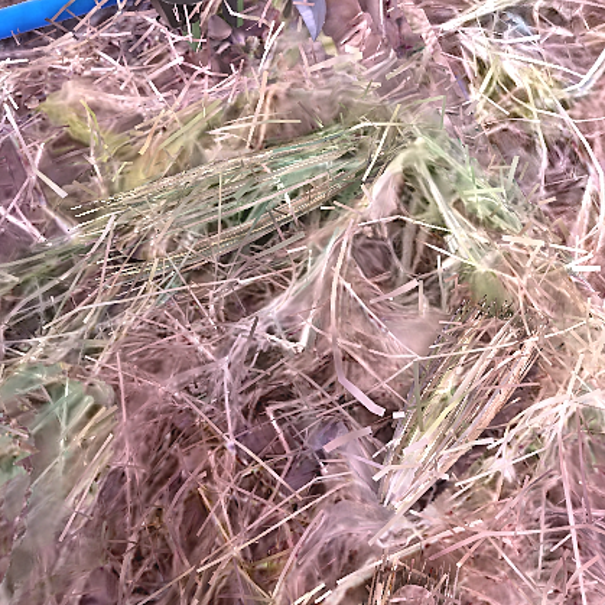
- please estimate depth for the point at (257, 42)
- 75.2 cm
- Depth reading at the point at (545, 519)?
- 49.1 cm
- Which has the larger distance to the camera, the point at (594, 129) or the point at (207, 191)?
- The point at (594, 129)
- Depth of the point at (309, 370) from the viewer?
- 51.9 cm
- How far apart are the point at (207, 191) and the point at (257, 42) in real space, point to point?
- 24.3 cm
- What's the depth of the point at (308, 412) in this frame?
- 49.1 cm
